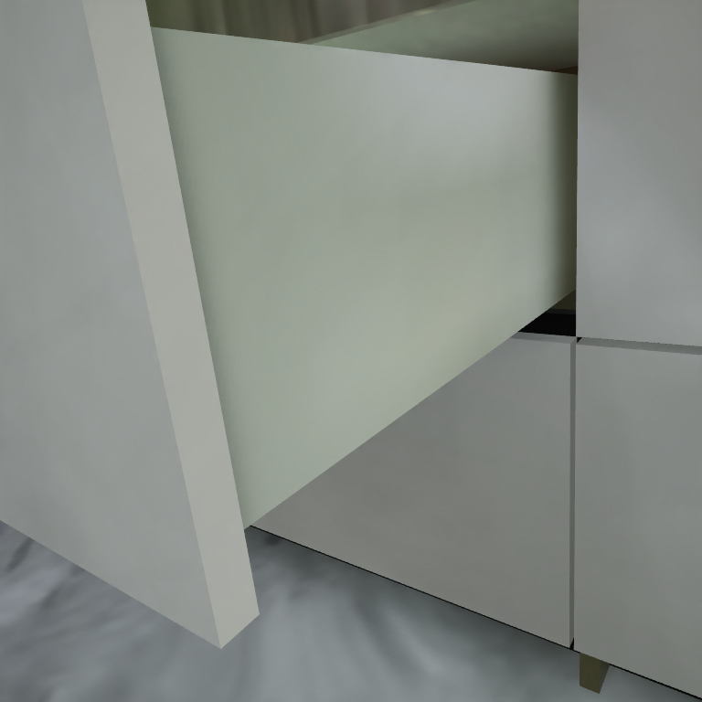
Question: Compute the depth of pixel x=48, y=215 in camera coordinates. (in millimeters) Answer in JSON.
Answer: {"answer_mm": 169}

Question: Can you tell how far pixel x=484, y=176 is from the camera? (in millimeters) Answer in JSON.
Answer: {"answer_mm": 349}

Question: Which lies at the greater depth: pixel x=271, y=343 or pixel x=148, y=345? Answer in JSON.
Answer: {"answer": "pixel x=271, y=343"}

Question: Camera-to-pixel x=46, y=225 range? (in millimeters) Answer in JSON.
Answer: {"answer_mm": 171}

